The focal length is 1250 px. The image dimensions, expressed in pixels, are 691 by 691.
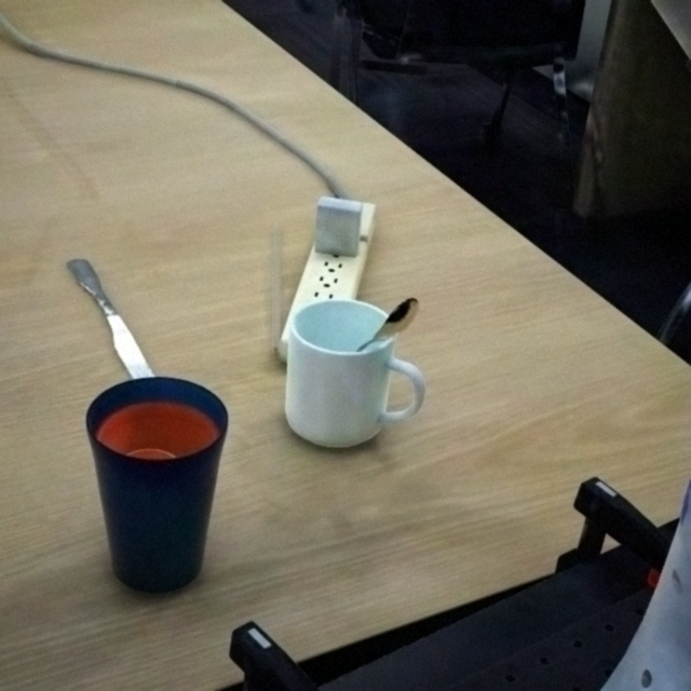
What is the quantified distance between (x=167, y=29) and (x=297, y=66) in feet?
0.66

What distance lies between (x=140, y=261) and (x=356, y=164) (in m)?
0.32

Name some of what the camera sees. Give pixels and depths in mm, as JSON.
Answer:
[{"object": "white mug", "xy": [347, 408], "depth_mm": 911}, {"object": "gray plug adapter", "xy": [346, 214], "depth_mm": 1120}, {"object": "silver knife", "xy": [132, 352], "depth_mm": 1020}, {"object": "clear straw", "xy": [275, 266], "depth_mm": 1151}, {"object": "silver spoon", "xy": [387, 330], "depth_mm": 847}, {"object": "gray power strip cord", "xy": [87, 62], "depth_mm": 1535}]

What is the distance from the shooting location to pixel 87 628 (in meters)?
0.77

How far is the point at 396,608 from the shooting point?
0.80 m

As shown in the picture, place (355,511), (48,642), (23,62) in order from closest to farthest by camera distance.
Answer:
1. (48,642)
2. (355,511)
3. (23,62)

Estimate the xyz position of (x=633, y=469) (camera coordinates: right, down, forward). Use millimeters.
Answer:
(218, 94, 948)

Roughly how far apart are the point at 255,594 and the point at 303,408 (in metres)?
0.17

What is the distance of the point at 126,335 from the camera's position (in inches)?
40.95

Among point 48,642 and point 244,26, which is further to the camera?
point 244,26

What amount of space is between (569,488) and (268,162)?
581 millimetres

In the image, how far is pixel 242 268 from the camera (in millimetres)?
1156

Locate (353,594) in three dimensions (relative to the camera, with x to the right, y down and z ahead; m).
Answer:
(0.005, 0.162, 0.812)

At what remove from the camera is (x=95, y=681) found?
73.3cm

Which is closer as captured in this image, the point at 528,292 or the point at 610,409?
the point at 610,409

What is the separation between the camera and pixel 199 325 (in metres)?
1.07

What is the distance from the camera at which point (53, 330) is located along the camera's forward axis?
3.419ft

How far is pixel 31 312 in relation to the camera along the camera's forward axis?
3.487 ft
